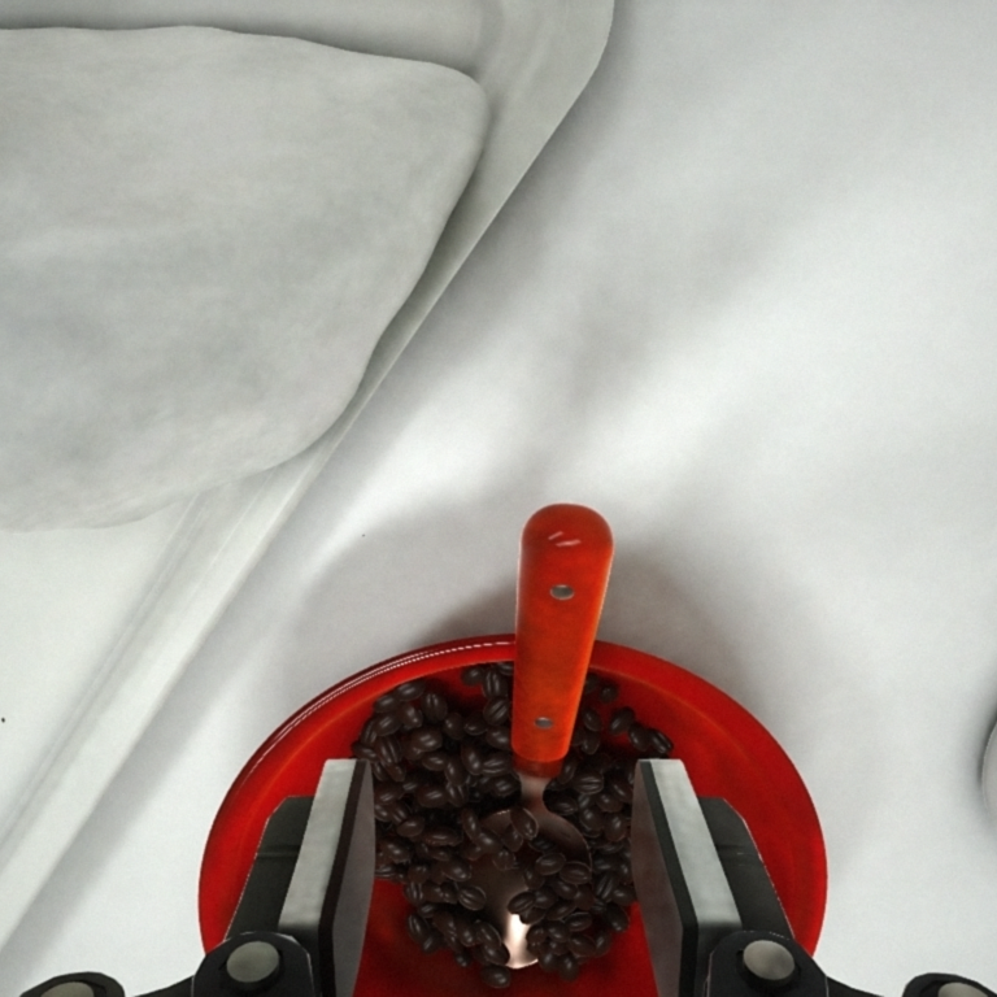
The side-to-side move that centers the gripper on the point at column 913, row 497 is 4.8 inches to the right.
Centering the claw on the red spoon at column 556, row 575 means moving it 0.4 inches to the right and 0.9 inches up.
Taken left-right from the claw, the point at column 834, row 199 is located 3.5 inches to the right.
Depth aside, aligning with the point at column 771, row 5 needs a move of 2.7 inches to the right and 5.4 inches up.
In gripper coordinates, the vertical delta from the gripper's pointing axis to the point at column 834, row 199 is 3.6 inches up.
